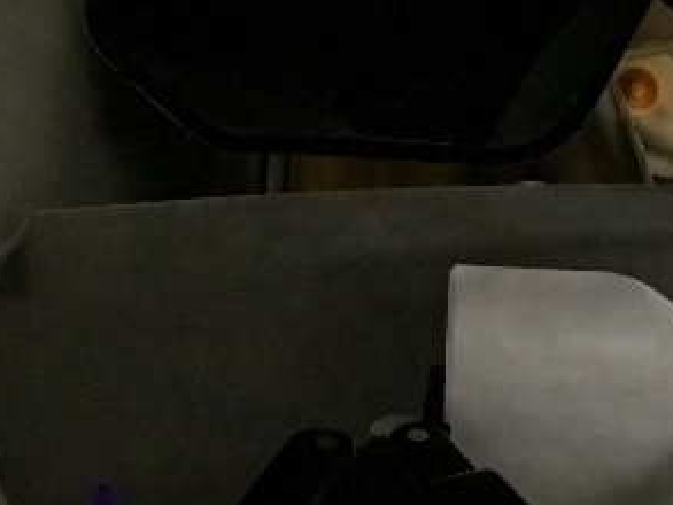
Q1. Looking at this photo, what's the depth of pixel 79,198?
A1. Approximately 38.0 cm

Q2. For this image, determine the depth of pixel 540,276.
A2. Approximately 14.8 cm

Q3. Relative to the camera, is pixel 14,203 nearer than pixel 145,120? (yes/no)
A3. Yes

